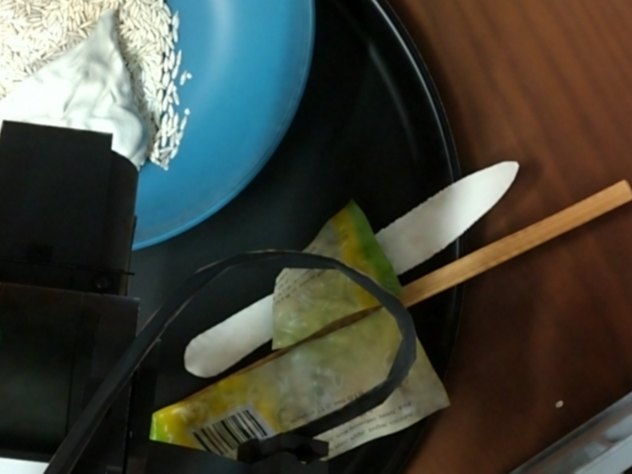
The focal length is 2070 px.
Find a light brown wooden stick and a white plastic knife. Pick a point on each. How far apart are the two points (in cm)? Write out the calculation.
Light brown wooden stick: pixel (585, 208), depth: about 90.0 cm
White plastic knife: pixel (478, 191), depth: about 90.7 cm
Gap in the image plane: about 4.7 cm
Depth gap = 90.7 - 90.0 = 0.7 cm
Total distance = sqrt(gap in the image plane^2 + depth gap^2) = sqrt(4.7^2 + 0.7^2) = 4.8 cm
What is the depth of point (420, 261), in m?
0.911
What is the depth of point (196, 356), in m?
0.910
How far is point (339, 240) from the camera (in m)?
0.887
